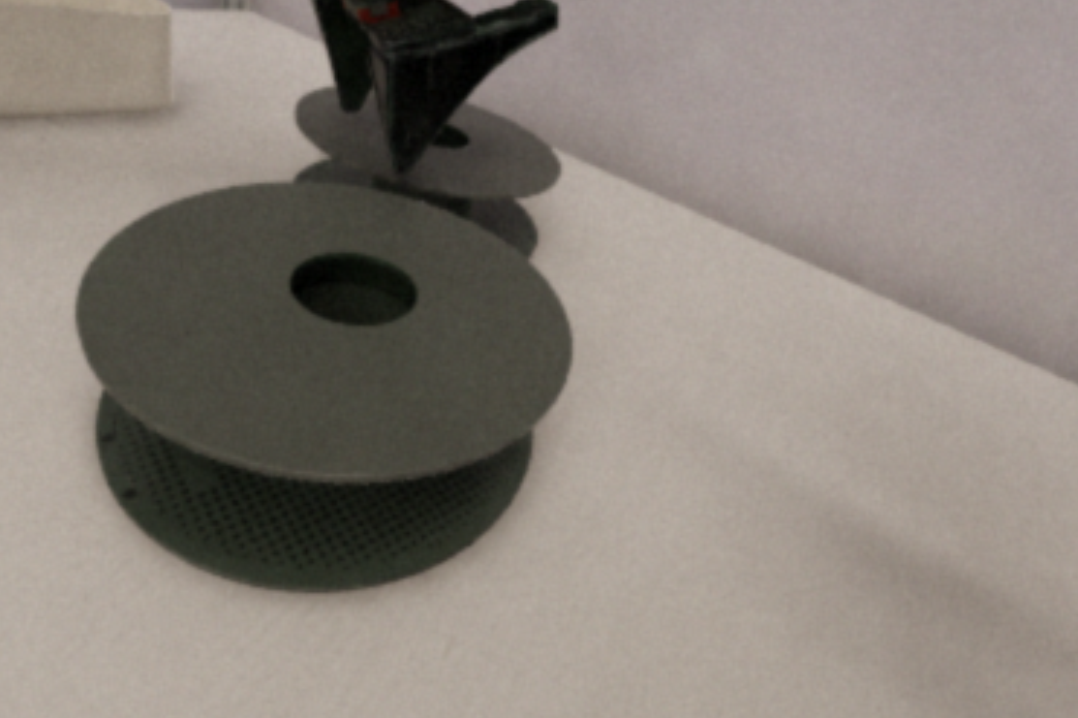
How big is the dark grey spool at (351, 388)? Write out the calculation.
Actual size ≈ 15.8 cm
Opposite edges: (105, 388), (563, 388)
Size in pixels = 563 - 105 = 458 px
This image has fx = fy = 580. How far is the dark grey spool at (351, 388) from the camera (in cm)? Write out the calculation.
Depth = focal length · actual size / size in pixels = 580 · 15.8 / 458 = 20.0 cm
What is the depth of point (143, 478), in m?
0.23
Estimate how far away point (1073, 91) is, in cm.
49.9
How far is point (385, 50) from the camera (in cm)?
27.5
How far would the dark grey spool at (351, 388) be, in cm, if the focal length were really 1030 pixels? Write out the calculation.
Depth = focal length · actual size / size in pixels = 1030 · 15.8 / 458 = 35.5 cm
